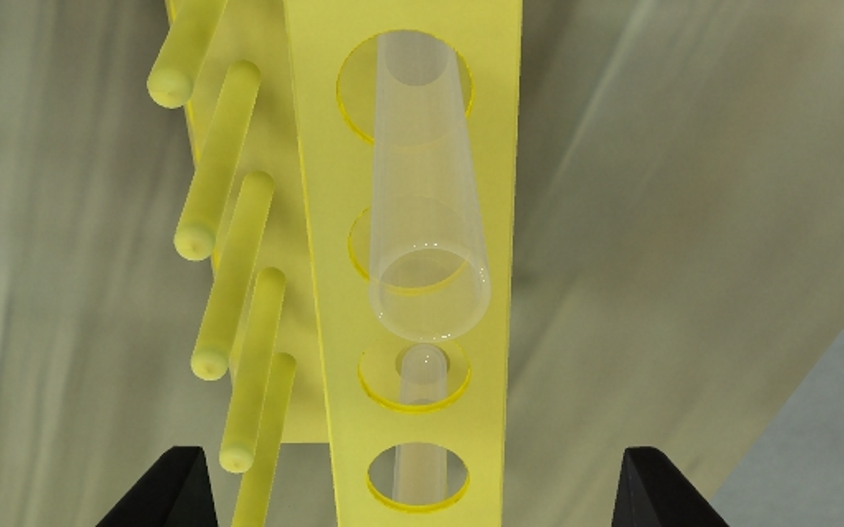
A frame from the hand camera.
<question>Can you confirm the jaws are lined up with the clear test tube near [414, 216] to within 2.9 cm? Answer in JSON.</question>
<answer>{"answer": true}</answer>
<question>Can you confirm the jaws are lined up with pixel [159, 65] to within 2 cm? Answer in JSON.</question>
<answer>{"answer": false}</answer>
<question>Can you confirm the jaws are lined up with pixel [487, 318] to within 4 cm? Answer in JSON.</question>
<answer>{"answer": false}</answer>
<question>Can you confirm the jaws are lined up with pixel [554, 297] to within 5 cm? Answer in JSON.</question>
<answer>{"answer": false}</answer>
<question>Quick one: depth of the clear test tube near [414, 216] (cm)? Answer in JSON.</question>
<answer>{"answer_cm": 11.2}</answer>
